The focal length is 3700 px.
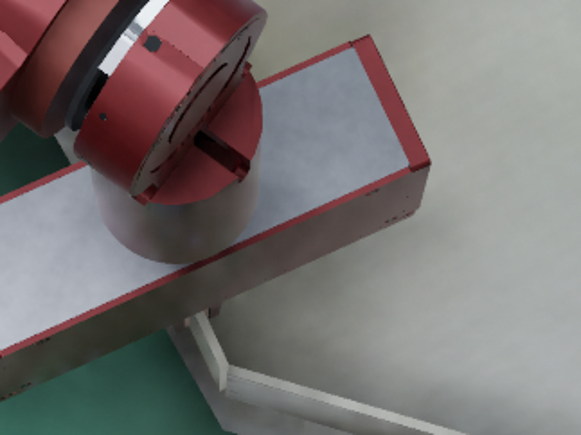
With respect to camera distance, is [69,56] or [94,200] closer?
[69,56]

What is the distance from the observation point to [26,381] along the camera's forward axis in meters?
1.10

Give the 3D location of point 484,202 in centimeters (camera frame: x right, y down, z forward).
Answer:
(6.5, -0.5, 124.0)

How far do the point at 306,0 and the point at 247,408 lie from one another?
0.461ft

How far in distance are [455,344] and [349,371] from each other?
1.44 inches

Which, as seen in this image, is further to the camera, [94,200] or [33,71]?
[94,200]

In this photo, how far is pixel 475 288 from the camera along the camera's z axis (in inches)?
48.63

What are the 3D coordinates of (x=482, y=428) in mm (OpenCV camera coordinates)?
(64, 70, 1227)

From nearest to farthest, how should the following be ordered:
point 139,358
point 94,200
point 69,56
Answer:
point 69,56
point 94,200
point 139,358

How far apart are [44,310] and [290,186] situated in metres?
0.08

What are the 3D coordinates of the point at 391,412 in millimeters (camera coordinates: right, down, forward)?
(32, 62, 1170)

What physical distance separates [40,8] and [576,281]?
0.39 metres

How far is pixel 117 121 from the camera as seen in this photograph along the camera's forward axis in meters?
0.90

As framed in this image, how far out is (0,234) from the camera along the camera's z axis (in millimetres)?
1055

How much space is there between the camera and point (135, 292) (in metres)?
1.05

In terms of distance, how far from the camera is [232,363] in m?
1.23

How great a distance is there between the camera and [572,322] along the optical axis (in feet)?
4.05

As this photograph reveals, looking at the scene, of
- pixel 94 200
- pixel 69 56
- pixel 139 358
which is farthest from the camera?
pixel 139 358

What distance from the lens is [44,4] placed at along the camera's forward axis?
890 mm

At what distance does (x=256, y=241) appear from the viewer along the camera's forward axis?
3.465ft

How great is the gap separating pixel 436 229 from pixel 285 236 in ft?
0.58

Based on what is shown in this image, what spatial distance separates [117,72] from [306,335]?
35.0 centimetres
